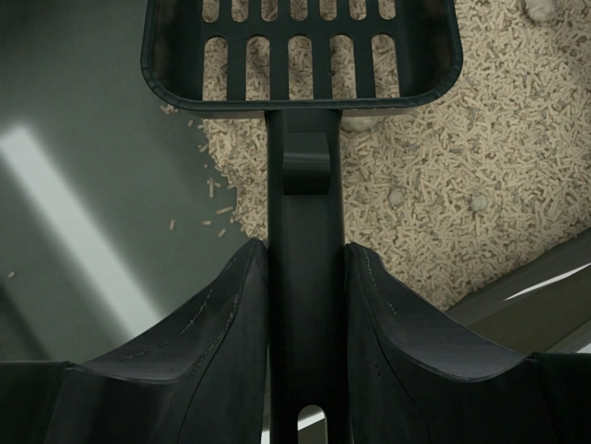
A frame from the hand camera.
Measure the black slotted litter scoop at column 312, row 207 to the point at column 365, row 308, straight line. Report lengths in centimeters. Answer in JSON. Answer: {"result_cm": 5.8}
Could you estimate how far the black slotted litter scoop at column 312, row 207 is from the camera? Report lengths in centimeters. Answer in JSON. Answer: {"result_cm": 14.7}
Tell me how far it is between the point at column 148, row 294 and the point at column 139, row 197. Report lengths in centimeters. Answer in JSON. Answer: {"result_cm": 4.4}
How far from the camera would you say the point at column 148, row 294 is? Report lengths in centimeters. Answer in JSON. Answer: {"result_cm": 23.3}
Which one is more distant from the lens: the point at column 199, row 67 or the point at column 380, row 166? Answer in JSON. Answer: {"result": "point at column 380, row 166"}
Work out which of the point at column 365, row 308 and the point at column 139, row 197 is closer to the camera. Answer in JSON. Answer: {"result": "point at column 365, row 308"}
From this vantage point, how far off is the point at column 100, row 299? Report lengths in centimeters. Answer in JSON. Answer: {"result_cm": 23.1}
